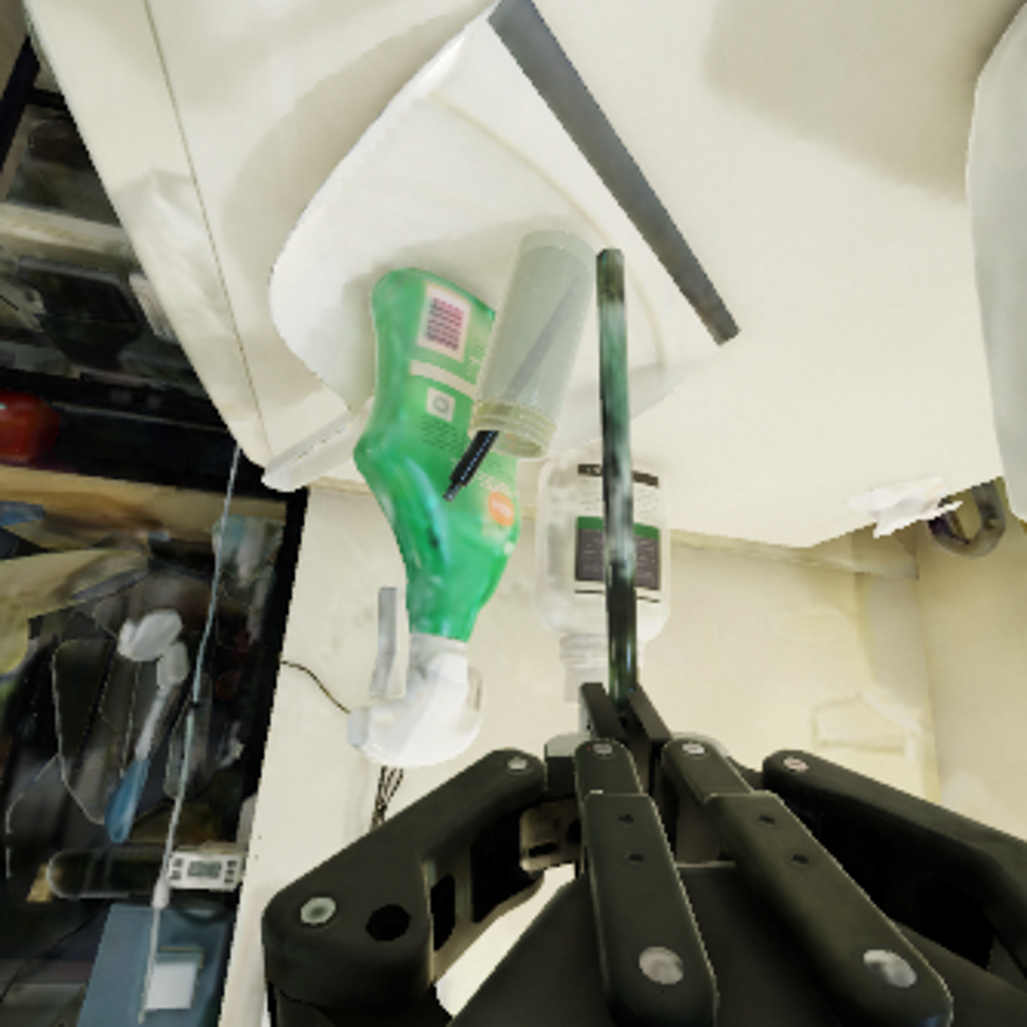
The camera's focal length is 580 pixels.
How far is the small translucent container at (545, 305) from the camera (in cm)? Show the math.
Actual span ≈ 4.4 cm
Opposite edges: (492, 331), (577, 354)
Span in pixels = √((577 - 492)² + (354 - 331)²) = 88 px
Depth = focal length · actual span / span in pixels = 580 · 4.4 / 88 = 29.0 cm
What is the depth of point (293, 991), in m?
0.075
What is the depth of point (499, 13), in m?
0.205
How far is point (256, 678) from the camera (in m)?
0.890
